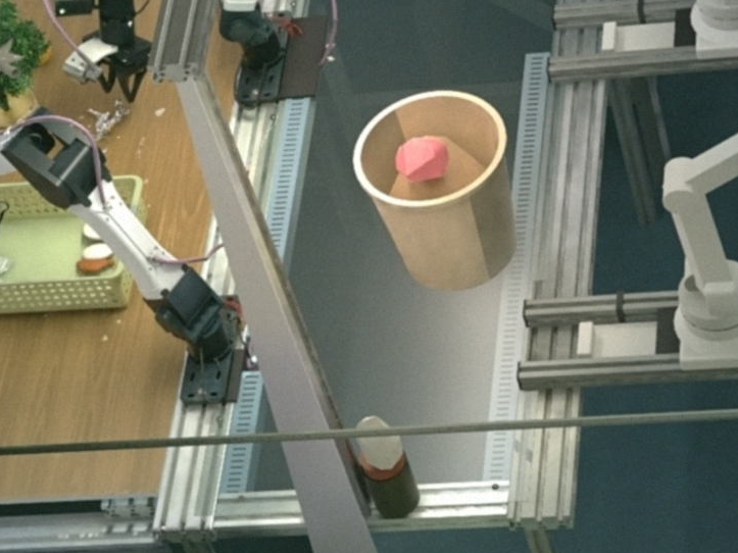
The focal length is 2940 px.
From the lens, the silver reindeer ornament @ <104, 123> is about 4.75 metres away.
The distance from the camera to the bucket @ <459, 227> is 4.24 metres.
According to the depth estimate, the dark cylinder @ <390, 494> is 4.08 metres from the camera.
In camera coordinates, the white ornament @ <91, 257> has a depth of 4.56 metres.
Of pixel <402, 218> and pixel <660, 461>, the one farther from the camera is pixel <660, 461>.
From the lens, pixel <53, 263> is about 4.59 metres away.
